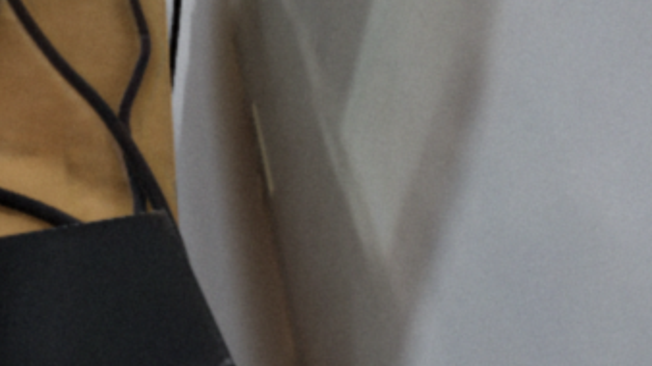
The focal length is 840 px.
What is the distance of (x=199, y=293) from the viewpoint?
9.37 inches

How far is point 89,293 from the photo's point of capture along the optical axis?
0.232 m

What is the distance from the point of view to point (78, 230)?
254 mm

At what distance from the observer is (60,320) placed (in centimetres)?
22.2

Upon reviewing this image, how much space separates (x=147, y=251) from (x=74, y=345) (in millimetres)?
42

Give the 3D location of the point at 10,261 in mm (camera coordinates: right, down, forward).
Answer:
(-87, 22, 238)

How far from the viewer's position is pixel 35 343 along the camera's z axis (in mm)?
214

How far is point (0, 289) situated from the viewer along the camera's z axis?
228mm

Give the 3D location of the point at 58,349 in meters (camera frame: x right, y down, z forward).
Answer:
(-0.066, 0.042, 0.213)

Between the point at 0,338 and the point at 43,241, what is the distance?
40 mm

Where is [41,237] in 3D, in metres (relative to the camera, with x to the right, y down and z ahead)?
(-0.082, 0.016, 0.248)

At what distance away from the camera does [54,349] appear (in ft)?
0.699

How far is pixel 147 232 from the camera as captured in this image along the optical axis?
258 millimetres

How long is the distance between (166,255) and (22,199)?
110mm

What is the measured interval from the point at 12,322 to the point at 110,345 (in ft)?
0.084

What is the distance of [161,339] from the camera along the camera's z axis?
8.70 inches

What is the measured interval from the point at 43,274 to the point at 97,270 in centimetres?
1.4
